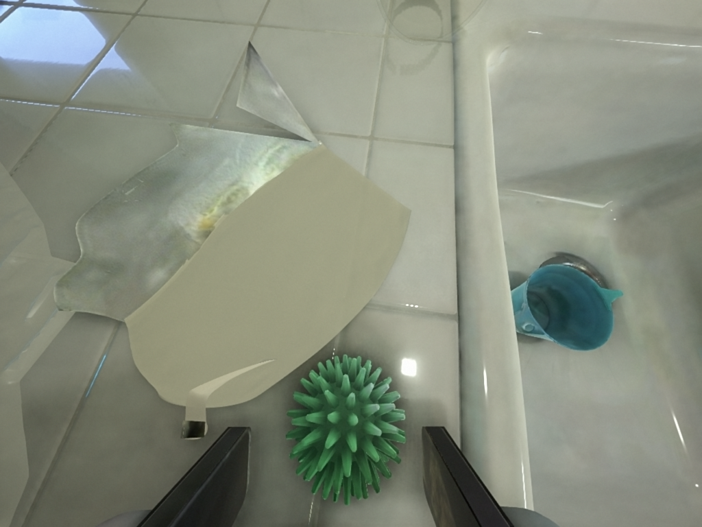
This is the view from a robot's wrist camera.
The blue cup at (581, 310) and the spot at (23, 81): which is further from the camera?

The blue cup at (581, 310).

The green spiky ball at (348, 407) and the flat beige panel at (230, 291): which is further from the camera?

The flat beige panel.

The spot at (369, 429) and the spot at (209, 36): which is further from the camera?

The spot at (209, 36).

